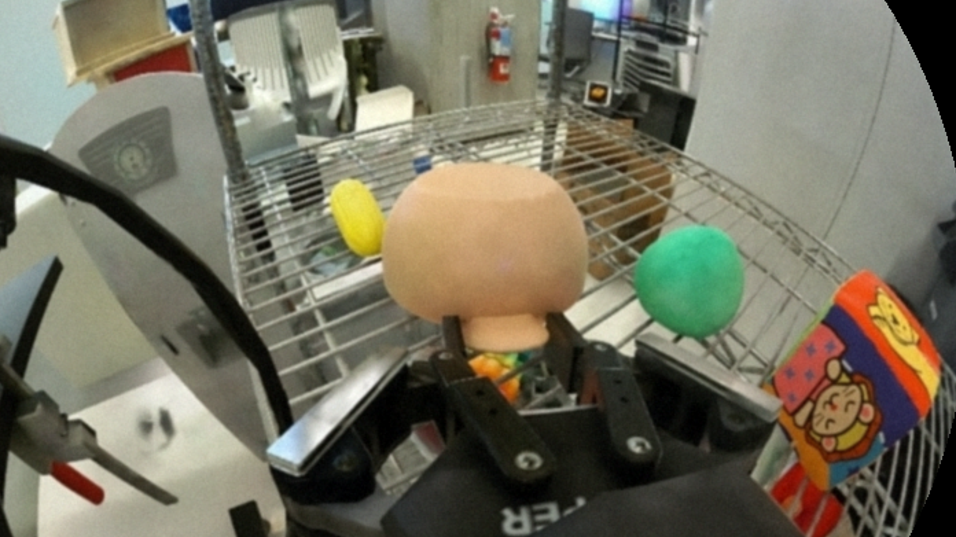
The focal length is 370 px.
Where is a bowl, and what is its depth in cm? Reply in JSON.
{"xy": [441, 224], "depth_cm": 16.1}
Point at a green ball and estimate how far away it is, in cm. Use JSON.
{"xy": [702, 295], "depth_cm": 15.7}
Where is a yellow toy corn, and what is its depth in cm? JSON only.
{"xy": [366, 225], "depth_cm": 22.9}
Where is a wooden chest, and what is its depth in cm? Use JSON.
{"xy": [129, 29], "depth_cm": 32.1}
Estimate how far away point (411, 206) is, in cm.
17.5
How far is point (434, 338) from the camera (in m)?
0.196
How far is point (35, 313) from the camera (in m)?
0.175
